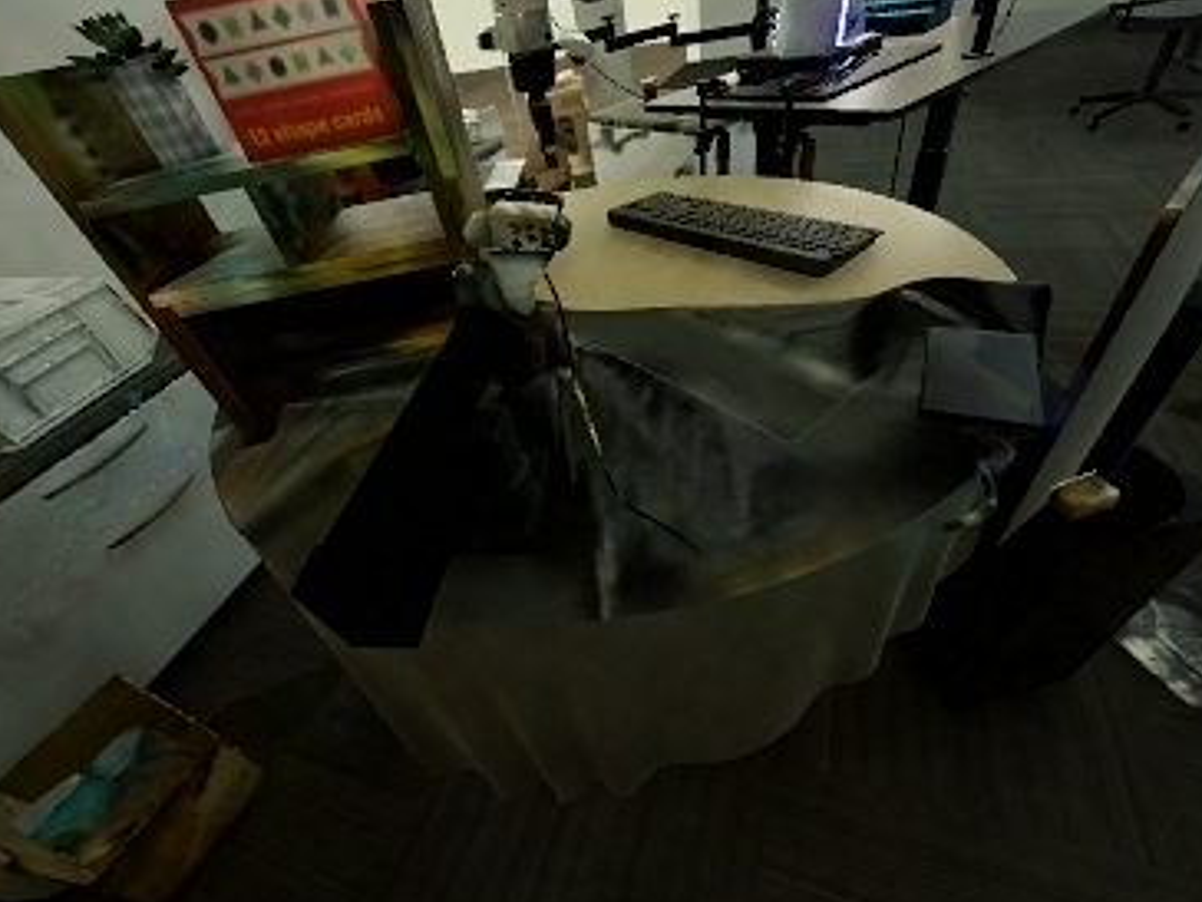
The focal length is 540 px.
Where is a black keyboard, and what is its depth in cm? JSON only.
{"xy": [761, 229], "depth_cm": 79.0}
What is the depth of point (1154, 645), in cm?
99.0
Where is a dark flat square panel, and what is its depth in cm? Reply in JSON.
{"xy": [979, 368], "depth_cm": 50.9}
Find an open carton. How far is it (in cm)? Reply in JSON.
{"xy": [176, 781], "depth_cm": 93.8}
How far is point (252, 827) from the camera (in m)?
1.010
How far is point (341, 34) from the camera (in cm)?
40.6
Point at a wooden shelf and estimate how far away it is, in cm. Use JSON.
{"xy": [265, 335], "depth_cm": 60.7}
